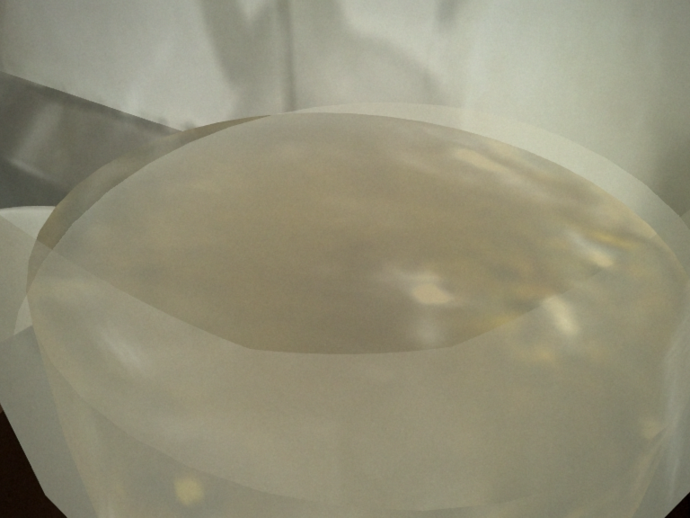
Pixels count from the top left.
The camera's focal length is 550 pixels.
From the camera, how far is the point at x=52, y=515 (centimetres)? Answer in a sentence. The point at x=52, y=515 sits about 5.8cm away.
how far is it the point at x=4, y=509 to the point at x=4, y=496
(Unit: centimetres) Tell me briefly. Best guess: 0.1cm.
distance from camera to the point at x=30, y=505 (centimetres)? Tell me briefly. Roughly 5.4cm from the viewpoint.
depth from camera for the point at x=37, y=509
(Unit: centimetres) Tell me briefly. Estimated at 5.5cm.
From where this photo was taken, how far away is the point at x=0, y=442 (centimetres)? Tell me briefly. 4.9cm, roughly.
